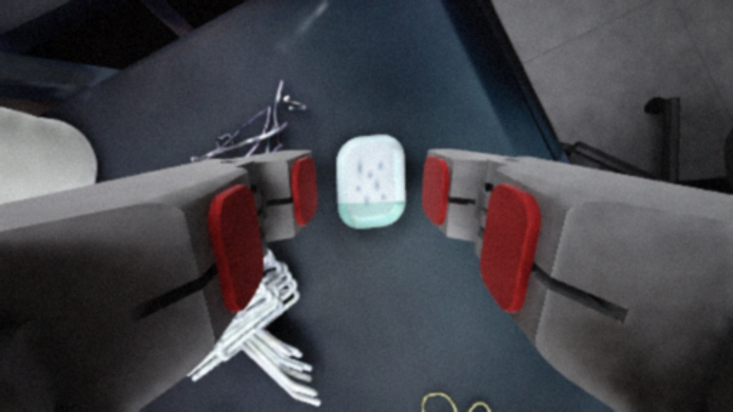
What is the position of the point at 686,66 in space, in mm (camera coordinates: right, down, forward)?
(1174, -512, 925)

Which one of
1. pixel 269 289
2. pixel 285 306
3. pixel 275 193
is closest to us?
pixel 275 193

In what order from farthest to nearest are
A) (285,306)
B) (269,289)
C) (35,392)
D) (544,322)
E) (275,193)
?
(285,306), (269,289), (275,193), (544,322), (35,392)

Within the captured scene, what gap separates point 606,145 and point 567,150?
19.5cm

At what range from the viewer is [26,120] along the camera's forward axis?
0.492 feet

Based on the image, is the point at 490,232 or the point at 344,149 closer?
the point at 490,232

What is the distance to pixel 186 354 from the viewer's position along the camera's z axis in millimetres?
51

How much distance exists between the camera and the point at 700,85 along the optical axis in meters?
0.93

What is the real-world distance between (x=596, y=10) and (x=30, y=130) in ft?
4.79

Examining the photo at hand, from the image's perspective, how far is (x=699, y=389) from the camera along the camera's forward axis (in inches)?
1.41

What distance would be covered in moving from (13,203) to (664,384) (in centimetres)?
10.8

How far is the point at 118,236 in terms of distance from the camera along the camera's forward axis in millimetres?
39

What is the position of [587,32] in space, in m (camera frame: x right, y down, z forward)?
(0.811, -0.637, 0.924)

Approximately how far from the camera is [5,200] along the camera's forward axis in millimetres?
141

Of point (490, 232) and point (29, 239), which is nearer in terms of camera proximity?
point (29, 239)

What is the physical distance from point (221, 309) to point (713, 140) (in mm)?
1591

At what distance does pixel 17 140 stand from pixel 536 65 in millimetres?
1228

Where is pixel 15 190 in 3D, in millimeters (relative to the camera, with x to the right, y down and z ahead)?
(-198, -8, 142)

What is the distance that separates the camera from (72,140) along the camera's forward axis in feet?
0.55

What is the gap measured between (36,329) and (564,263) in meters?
0.08

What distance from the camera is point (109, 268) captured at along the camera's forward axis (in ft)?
0.13

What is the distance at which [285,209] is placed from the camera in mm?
107

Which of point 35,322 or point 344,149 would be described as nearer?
point 35,322
